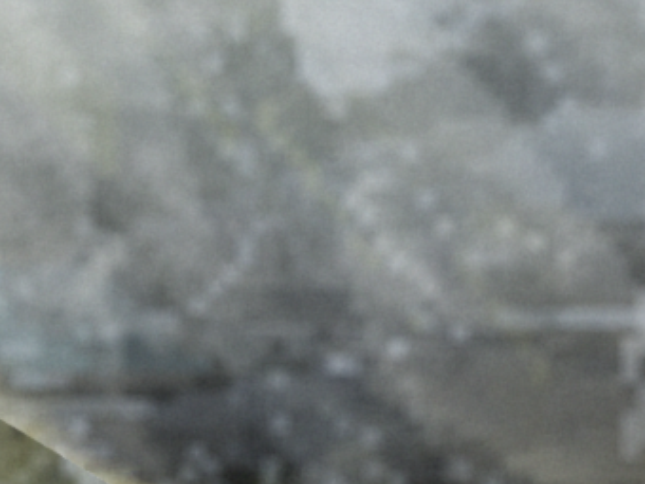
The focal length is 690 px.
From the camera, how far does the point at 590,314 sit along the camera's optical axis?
0.34 metres

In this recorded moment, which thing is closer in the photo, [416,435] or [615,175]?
[615,175]

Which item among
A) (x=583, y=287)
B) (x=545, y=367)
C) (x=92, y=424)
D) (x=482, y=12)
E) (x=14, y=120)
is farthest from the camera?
(x=92, y=424)

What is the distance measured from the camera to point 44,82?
28.7 cm

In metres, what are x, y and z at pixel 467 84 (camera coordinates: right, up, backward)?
(0.055, 0.059, -0.255)

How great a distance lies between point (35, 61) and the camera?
0.918 feet

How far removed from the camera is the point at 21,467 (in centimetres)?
52.6

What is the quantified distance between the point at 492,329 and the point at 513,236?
0.07m

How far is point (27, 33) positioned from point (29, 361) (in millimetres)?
255

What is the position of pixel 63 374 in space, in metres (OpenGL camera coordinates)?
(-0.166, -0.085, -0.466)

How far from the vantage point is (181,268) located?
0.36m

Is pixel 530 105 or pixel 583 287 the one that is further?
pixel 583 287

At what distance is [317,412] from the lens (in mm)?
456

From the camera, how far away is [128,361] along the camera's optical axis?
442 millimetres

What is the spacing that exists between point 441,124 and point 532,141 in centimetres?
3.7

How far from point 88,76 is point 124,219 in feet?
0.27

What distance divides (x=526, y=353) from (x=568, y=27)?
199 mm

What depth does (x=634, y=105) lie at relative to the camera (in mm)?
250

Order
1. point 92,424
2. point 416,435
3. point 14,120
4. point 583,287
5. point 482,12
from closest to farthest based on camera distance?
1. point 482,12
2. point 14,120
3. point 583,287
4. point 416,435
5. point 92,424

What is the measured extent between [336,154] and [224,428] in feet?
0.88

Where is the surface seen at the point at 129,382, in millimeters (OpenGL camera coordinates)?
(-123, -89, -461)

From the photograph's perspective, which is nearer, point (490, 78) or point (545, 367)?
point (490, 78)

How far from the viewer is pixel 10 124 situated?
30.8 centimetres
